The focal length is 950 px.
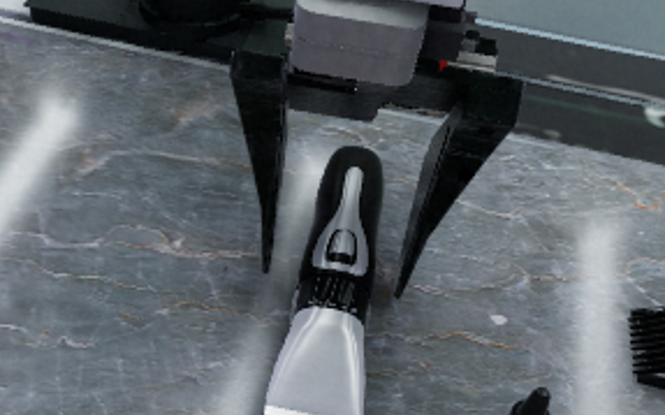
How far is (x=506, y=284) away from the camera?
0.476 metres

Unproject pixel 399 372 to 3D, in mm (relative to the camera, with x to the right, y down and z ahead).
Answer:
(30, 73, 423)

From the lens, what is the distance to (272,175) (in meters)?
0.410

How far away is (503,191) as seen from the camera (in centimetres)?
53.0

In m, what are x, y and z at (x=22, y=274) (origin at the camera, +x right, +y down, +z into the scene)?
(-0.146, 0.031, 0.436)

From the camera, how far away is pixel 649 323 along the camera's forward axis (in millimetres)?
457

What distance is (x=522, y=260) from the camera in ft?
1.607

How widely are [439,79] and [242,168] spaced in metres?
0.176

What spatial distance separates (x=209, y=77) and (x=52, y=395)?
0.814ft

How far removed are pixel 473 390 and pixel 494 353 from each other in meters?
0.026

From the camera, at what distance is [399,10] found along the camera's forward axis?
0.313 m

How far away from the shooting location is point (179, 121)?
53.9 cm

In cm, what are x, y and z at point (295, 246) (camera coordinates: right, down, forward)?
(-1.9, 2.0, 47.5)

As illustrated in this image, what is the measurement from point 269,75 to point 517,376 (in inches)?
7.01

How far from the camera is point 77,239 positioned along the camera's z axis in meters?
0.458

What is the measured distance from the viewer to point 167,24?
581 millimetres
